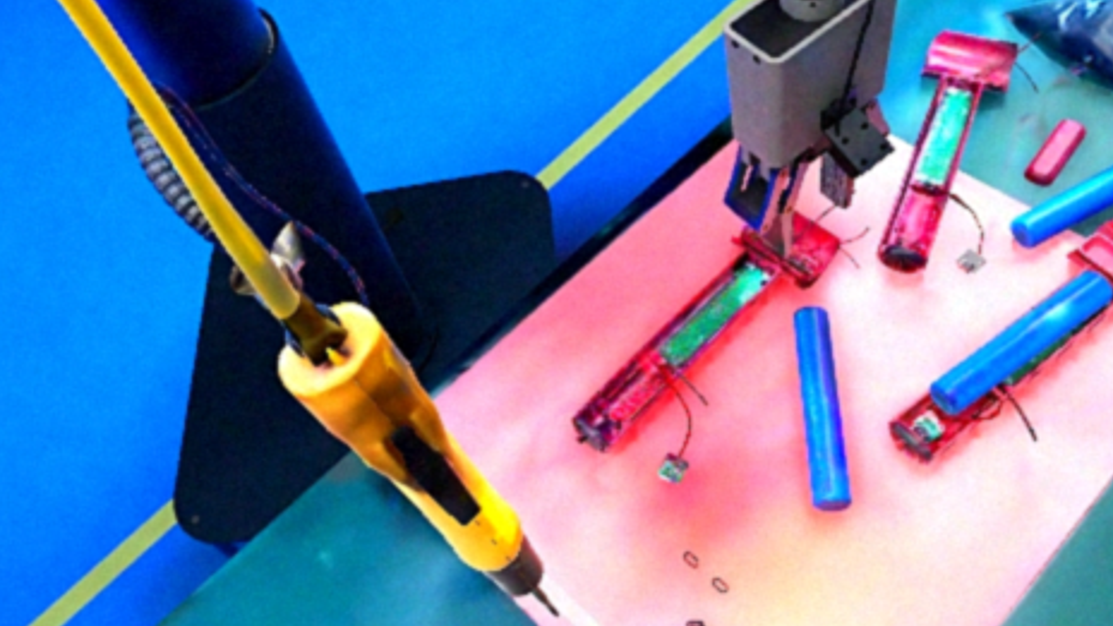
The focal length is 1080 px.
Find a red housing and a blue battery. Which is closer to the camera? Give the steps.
Red housing: at (665, 370), depth ≈ 76.7 cm
Blue battery: at (831, 488), depth ≈ 68.1 cm
Comparison: 68.1 < 76.7
Closer to the camera: blue battery
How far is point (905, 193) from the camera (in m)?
0.82
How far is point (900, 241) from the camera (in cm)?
79.8
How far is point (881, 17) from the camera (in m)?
0.60
